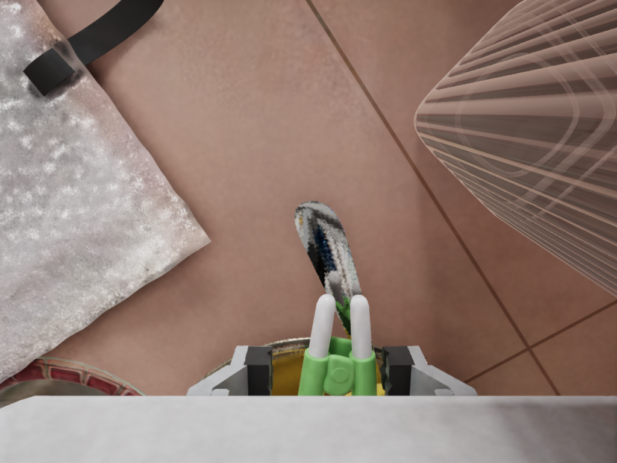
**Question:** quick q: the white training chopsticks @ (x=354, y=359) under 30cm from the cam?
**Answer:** Yes

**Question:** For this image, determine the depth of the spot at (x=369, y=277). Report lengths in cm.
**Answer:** Maybe 23.0cm.

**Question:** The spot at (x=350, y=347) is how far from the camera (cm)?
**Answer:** About 18.6cm from the camera.

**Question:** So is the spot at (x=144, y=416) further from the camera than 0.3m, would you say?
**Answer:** No

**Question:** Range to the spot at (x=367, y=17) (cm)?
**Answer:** I'd estimate 20.0cm.

